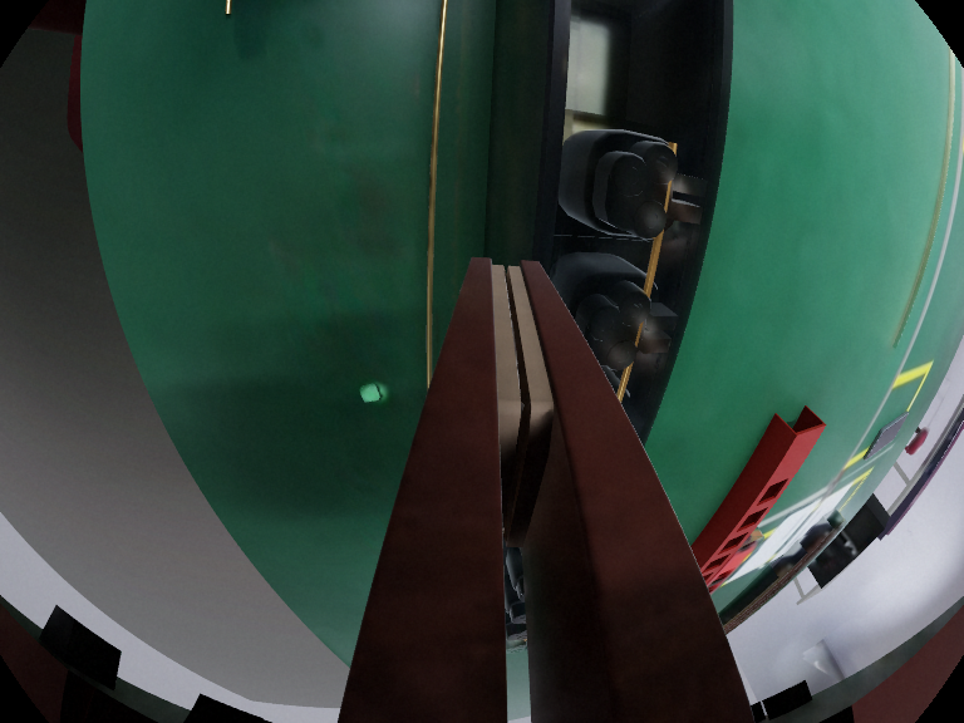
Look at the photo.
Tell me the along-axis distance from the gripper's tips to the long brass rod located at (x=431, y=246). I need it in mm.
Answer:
Approx. 85 millimetres.
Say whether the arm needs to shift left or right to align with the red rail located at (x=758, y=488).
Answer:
Right.
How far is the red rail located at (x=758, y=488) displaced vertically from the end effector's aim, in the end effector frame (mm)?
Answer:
Down: 218 millimetres.
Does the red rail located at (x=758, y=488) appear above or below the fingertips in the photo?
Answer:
Below.
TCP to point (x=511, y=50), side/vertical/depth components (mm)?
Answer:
Right: 5 millimetres, then up: 64 millimetres, then forward: 66 millimetres.
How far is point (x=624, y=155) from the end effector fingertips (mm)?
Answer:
Approx. 56 millimetres.
